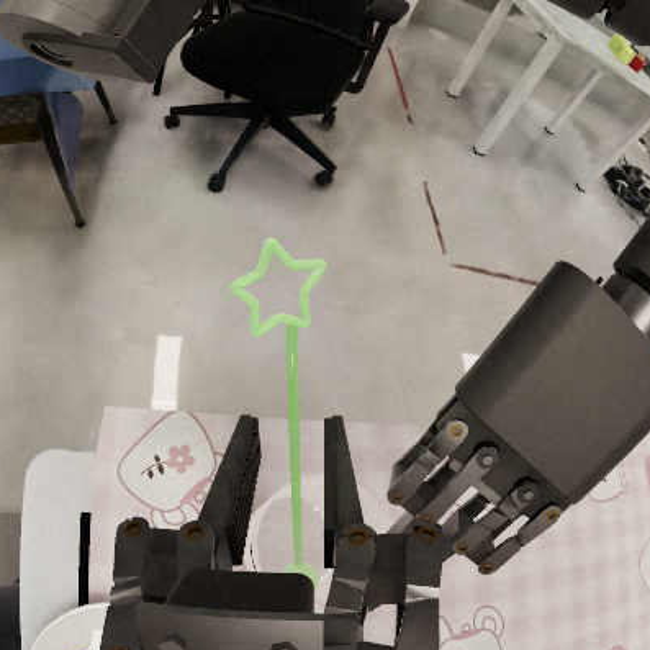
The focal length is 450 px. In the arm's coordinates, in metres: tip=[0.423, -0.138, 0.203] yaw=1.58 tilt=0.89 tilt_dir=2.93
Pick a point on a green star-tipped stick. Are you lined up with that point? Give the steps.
Green star-tipped stick: pixel (290, 328)
Spot straight below the gripper: (248, 490)
Gap right in the picture ~ -0.005 m (measured parallel to the ground, though from here the point appears right of the landing spot)
Gap up in the picture ~ 0.047 m
Picture right, in the arm's axes = (cos(yaw), sin(yaw)) = (cos(1.58), sin(1.58)) = (-0.009, 1.000)
Picture up, in the arm's axes = (-sin(yaw), cos(yaw)) = (-1.000, -0.009)
Move = gap right * picture right + gap up * picture up = -0.005 * (-0.009, 1.000) + 0.047 * (-1.000, -0.009) = (-0.047, -0.005) m
Goal = tip + move = (0.423, -0.138) + (-0.047, -0.005) = (0.376, -0.143) m
Length of the move = sqrt((-0.047)**2 + (-0.005)**2) = 0.047 m
Lined up (within 0.02 m)? 0.047 >= 0.02, so no
